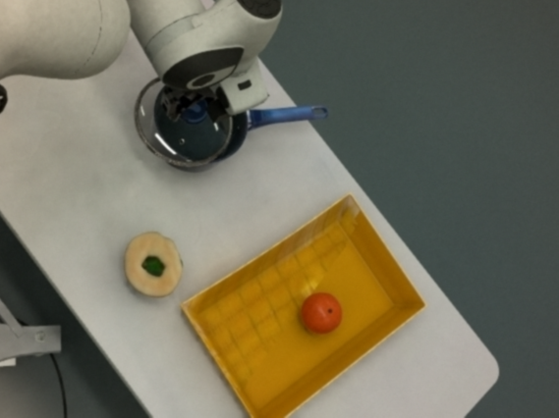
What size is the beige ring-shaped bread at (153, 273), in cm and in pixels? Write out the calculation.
Real size ≈ 11.1 cm
Opposite edges: (153, 231), (153, 297)
Size in the image = 297 − 231 = 66 px
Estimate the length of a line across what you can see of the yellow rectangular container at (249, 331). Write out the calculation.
Real size ≈ 39.1 cm
Opposite edges: (220, 369), (393, 255)
Size in the image = √((393 − 220)² + (369 − 255)²) = 207 px
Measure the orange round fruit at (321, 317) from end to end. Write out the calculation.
Real size ≈ 7.3 cm
Opposite edges: (321, 292), (321, 334)
Size in the image = 334 − 292 = 42 px
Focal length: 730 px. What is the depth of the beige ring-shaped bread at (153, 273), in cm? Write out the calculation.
Distance from the camera = focal length × real size ÷ size in the image = 730 × 11.1 ÷ 66 = 122.8 cm
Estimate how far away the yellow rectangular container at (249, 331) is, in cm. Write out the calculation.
Distance from the camera = focal length × real size ÷ size in the image = 730 × 39.1 ÷ 207 = 137.9 cm
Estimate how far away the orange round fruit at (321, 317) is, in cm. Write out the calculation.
Distance from the camera = focal length × real size ÷ size in the image = 730 × 7.3 ÷ 42 = 126.9 cm
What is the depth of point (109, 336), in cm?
121.6
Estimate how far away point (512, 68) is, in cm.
271.2
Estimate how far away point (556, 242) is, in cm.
251.6
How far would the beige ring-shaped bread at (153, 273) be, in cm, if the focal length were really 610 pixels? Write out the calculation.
Distance from the camera = focal length × real size ÷ size in the image = 610 × 11.1 ÷ 66 = 102.6 cm
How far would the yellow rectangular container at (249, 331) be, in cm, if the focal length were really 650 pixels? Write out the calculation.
Distance from the camera = focal length × real size ÷ size in the image = 650 × 39.1 ÷ 207 = 122.8 cm
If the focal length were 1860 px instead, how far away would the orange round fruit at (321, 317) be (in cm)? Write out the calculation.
Distance from the camera = focal length × real size ÷ size in the image = 1860 × 7.3 ÷ 42 = 323.3 cm
